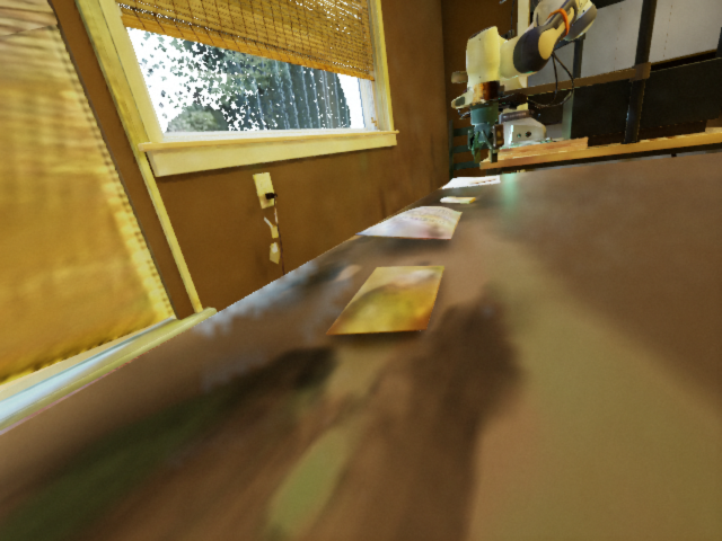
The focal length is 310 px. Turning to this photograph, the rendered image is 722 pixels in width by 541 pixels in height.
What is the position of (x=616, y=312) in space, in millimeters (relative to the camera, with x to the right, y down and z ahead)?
(191, 32, 231)

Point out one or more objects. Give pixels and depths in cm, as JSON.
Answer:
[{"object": "wall socket", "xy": [264, 183], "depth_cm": 110.3}]

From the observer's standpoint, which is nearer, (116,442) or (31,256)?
(116,442)

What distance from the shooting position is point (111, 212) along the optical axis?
0.75 metres

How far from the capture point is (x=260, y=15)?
1107 millimetres

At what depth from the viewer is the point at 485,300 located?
27.9cm

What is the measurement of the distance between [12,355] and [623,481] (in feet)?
3.12

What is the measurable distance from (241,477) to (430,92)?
2784 mm

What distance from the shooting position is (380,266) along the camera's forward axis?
1.322ft

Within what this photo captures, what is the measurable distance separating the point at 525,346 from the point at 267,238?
104.8 centimetres

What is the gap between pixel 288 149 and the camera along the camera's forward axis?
117.0 centimetres

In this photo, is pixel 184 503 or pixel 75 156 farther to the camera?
pixel 75 156

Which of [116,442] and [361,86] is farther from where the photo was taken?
[361,86]

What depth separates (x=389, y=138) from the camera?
1.86 m

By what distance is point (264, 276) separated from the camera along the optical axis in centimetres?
113.7

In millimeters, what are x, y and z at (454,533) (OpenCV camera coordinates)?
(35, 100, 117)

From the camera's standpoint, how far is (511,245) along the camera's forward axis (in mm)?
403

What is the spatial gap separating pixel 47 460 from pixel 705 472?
328 mm
